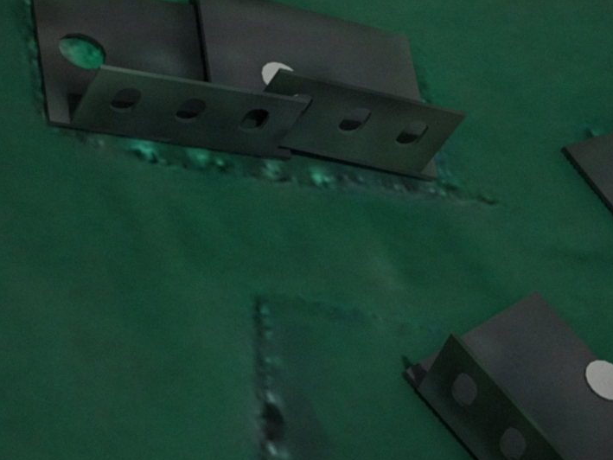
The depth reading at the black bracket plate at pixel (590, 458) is 21.8 in.
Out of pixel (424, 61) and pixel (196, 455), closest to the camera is pixel (196, 455).
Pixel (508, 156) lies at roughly 24.2 in from the camera.
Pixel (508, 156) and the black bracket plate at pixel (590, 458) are 3.7 in apart.
